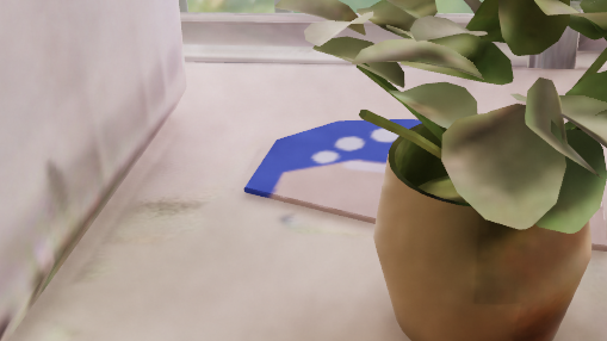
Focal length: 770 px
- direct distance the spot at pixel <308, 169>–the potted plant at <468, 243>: 0.207 metres
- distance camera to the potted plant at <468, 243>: 0.322 metres
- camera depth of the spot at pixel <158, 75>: 0.539 metres
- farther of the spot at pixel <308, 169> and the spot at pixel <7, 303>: the spot at pixel <308, 169>
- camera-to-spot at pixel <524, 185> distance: 0.213 metres
